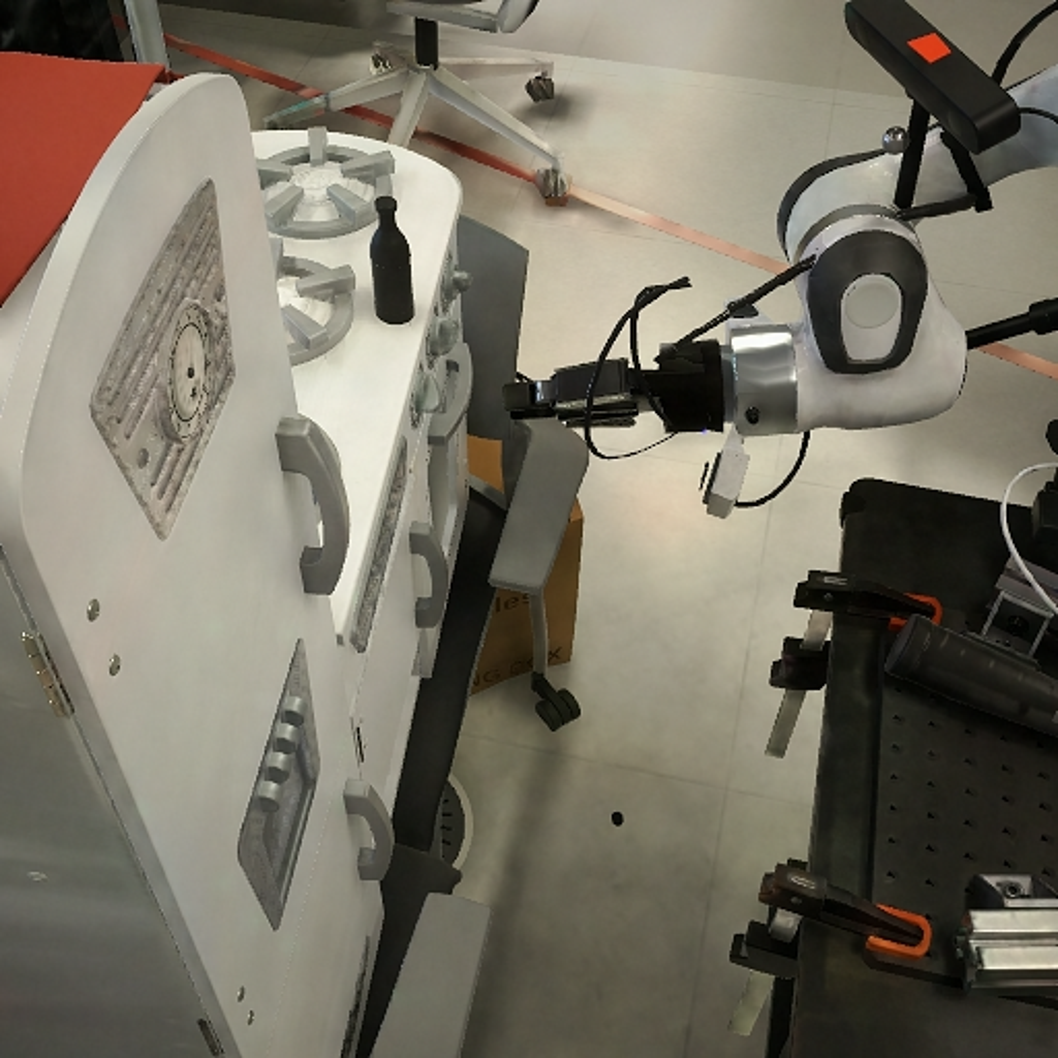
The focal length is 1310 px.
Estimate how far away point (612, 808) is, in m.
1.754
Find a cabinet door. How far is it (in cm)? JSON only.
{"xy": [354, 889], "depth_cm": 97.7}
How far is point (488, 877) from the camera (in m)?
1.686
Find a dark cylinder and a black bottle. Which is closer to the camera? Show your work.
Dark cylinder: at (974, 680), depth ≈ 93.2 cm
Black bottle: at (397, 292), depth ≈ 102.8 cm
Comparison: 93.2 < 102.8
Closer: dark cylinder
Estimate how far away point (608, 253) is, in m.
2.578
